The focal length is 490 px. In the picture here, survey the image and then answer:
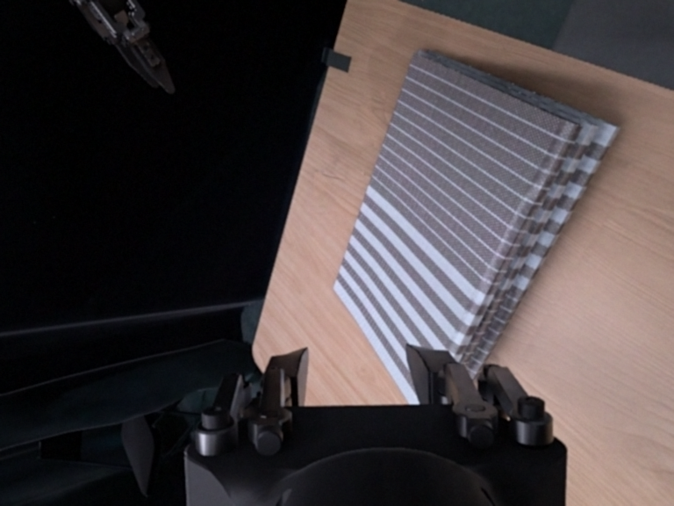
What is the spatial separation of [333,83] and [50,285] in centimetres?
126.2

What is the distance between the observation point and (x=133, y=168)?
4.752 feet

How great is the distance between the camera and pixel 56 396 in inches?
60.56

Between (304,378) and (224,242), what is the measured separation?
160.3cm

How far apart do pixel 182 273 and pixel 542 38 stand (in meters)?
1.31

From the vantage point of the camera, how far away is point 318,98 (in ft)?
5.42

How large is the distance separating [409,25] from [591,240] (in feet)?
0.98

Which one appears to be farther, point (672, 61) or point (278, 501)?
point (672, 61)

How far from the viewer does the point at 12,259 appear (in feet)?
4.61

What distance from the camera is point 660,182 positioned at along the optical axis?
36.4cm

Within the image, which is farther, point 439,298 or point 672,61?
point 672,61

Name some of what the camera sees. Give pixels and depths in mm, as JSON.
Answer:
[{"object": "striped placemat", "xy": [476, 191], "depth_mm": 431}]

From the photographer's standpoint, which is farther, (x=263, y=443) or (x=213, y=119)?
(x=213, y=119)

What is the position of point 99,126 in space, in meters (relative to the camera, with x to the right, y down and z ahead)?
(-0.646, -0.343, 1.341)

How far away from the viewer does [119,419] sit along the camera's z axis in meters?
1.65

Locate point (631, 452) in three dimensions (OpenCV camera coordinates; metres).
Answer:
(0.235, 0.160, 0.394)

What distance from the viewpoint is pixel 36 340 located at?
164.0 cm

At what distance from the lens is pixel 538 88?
0.43 m
